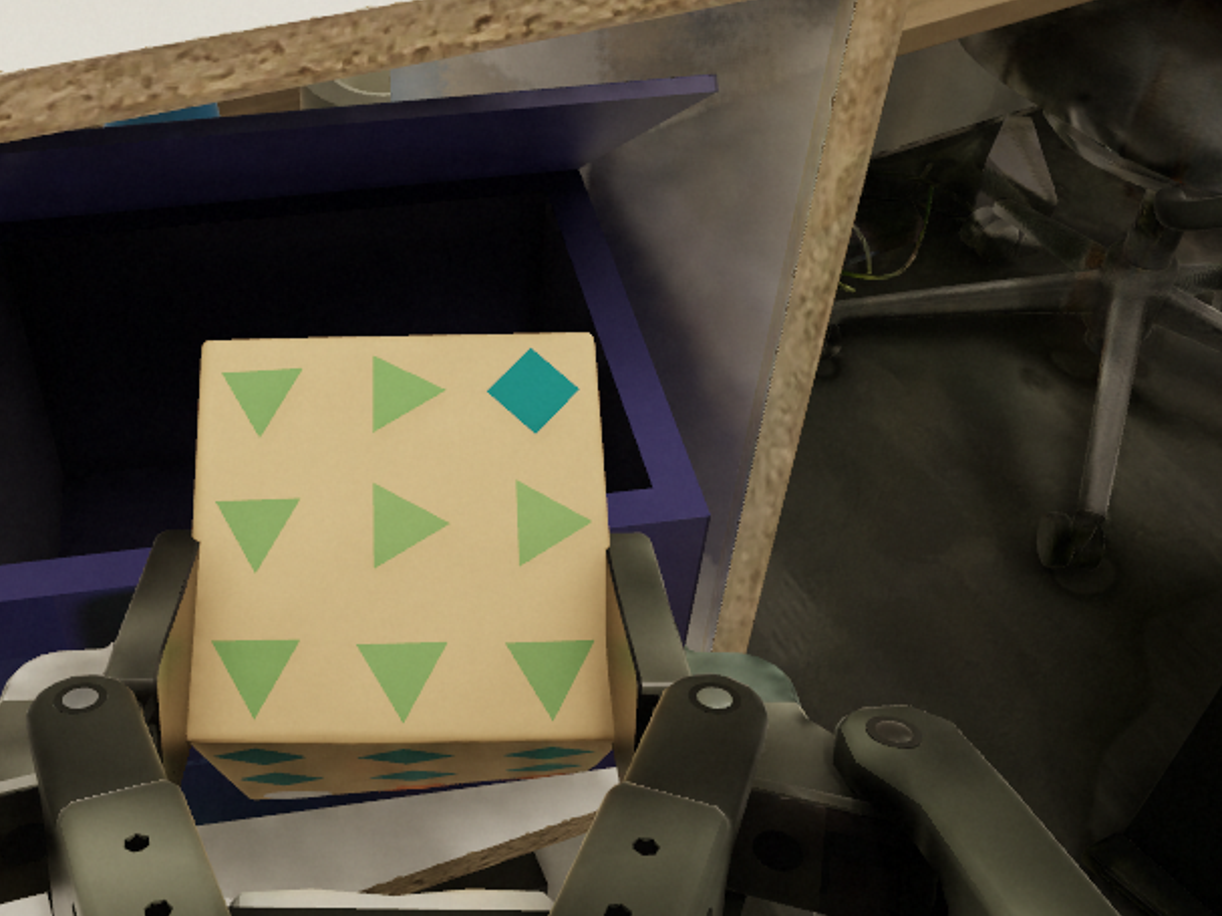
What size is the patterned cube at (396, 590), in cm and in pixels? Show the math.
Real size ≈ 6.6 cm
Endpoints: (391, 336), (400, 789)
Size in the image = sqrt((400 - 391)^2 + (789 - 336)^2) = 453 px
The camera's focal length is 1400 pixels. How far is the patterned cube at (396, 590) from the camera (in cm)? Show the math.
Depth = focal length * real size / size in the image = 1400 * 6.6 / 453 = 20.4 cm
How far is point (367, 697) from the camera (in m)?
0.182
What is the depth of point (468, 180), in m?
0.410
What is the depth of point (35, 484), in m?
0.402
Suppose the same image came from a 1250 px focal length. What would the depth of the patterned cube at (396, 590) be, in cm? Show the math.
Depth = focal length * real size / size in the image = 1250 * 6.6 / 453 = 18.2 cm
